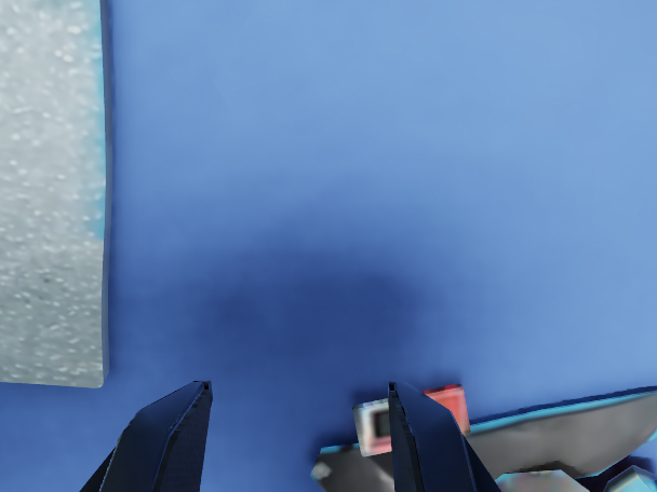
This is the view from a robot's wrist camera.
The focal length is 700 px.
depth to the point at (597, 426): 19.1 cm.
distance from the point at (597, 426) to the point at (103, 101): 15.0 cm.
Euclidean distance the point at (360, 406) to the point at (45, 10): 12.1 cm.
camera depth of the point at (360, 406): 18.7 cm.
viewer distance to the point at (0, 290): 16.5 cm.
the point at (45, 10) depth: 13.9 cm.
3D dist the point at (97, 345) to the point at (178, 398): 5.5 cm.
